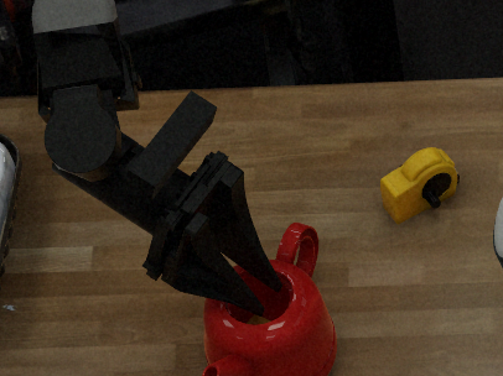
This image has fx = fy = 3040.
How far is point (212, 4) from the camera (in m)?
2.820
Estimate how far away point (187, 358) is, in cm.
256.7
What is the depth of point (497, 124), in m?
2.686
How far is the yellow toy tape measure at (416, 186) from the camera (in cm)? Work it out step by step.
Real span ≈ 7.2 cm
Edge pixels: (386, 210), (451, 160)
Span in pixels = √((451 − 386)² + (210 − 160)²) = 82 px
Depth = focal length × real span ÷ span in pixels = 3040 × 7.2 ÷ 82 = 266.9 cm
